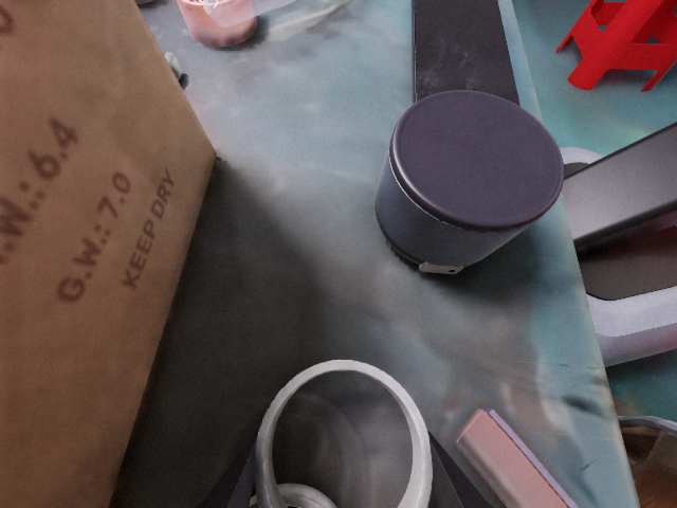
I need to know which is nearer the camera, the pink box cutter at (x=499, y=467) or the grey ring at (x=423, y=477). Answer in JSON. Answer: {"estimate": "grey ring"}
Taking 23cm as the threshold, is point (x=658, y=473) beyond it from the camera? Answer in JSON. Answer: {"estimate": true}
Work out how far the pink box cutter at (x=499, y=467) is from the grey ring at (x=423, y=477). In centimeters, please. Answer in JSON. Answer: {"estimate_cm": 5.4}
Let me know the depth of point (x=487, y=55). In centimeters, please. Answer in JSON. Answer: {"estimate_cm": 20.9}
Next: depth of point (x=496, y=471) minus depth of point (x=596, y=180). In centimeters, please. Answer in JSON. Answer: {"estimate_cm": -35.6}
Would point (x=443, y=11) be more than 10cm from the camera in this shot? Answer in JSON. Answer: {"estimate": true}
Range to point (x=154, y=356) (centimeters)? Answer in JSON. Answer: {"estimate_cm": 13.0}
